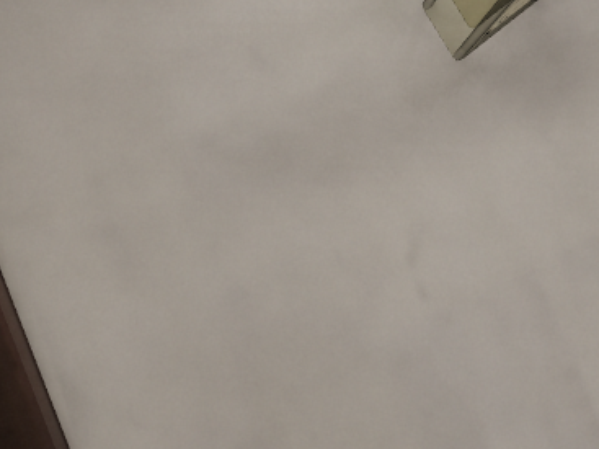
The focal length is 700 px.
1. Estimate the distance between the camera and pixel [345, 208].
a) 96 mm b) 135 mm c) 69 mm d) 189 mm
d
2. Depth estimate for pixel [425, 286], please.
a) 188 mm b) 323 mm
a
3. What depth would a depth sensor at the camera report for pixel [524, 102]?
a) 305 mm b) 188 mm
b
